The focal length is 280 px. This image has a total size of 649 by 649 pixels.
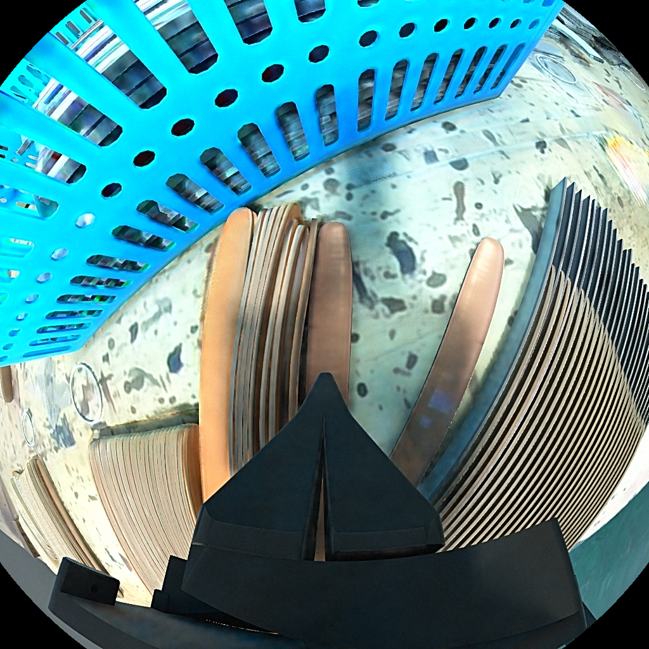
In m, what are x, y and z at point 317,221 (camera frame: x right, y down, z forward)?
(-0.004, -0.049, 0.127)

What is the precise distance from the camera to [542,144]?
0.12 metres

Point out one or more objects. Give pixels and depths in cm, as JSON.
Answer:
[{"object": "stack strip", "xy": [473, 500], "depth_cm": 9.9}, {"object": "brown strip", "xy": [411, 449], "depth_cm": 12.4}, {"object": "blue plastic basket", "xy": [291, 37], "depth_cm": 5.1}]

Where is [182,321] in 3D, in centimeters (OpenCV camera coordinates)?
(-8.6, -0.2, 15.4)

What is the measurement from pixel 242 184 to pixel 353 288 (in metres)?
0.08

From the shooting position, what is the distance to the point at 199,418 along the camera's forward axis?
126 mm

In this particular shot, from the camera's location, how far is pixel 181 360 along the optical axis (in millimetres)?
152

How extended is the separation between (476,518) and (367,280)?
134 mm

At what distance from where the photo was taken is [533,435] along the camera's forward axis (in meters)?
0.10

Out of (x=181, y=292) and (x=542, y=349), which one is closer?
(x=542, y=349)

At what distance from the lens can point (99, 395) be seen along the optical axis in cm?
16.1

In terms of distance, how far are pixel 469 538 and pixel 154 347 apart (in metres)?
0.21

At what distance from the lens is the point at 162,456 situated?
0.419ft

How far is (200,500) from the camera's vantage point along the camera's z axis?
0.426ft

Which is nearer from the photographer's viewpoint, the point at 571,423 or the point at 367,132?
the point at 571,423

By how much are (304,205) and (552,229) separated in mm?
141

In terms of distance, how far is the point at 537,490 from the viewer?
9.4 centimetres

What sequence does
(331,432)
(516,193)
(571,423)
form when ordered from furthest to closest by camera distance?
(516,193)
(571,423)
(331,432)
